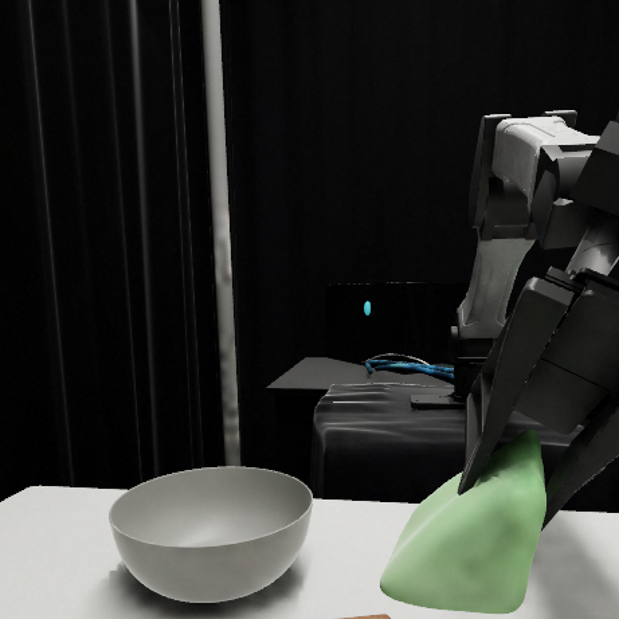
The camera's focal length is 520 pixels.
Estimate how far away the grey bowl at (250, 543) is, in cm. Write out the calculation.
True size ≈ 14.9 cm
Edges: (112, 535), (307, 535)
Size in the image = 307 − 112 = 195 px
Depth = focal length × true size / size in the image = 520 × 14.9 / 195 = 39.7 cm
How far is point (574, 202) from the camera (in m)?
0.34
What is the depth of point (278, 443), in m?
1.60
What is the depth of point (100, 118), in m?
1.19
